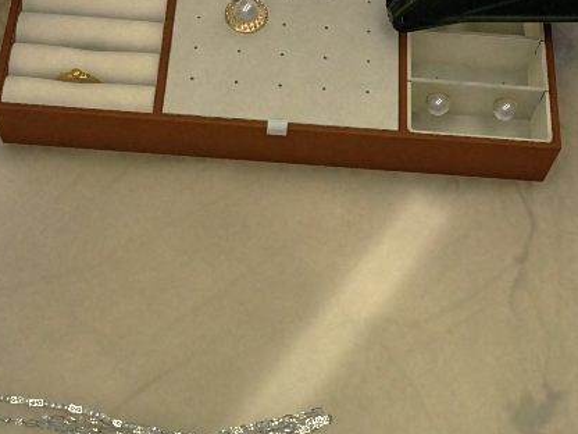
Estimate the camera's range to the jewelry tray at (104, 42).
roughly 37.8 centimetres

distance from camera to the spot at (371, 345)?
roughly 34.7 centimetres

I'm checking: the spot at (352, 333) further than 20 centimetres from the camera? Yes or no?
yes

